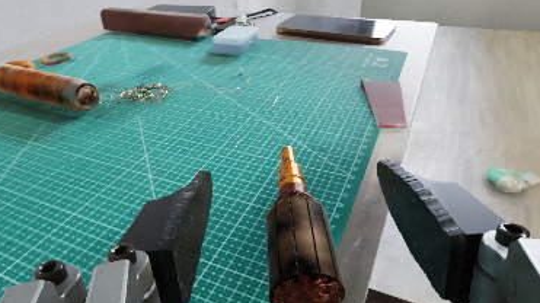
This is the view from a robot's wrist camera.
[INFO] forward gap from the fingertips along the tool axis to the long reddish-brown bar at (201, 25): 40.3 cm
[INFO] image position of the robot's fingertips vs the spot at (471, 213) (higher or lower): higher
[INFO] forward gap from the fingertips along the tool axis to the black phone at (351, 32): 37.7 cm
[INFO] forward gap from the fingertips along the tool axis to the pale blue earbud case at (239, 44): 33.9 cm
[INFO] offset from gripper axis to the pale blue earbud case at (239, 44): left by 4.3 cm, then up by 3.7 cm
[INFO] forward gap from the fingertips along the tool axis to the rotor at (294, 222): 1.4 cm
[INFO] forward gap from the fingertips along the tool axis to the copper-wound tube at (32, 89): 21.3 cm
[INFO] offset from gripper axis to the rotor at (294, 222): right by 0.3 cm, then down by 2.9 cm
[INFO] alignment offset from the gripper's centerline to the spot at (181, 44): left by 12.9 cm, then up by 3.5 cm
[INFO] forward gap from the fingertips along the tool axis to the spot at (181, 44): 39.6 cm
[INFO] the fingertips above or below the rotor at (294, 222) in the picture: above
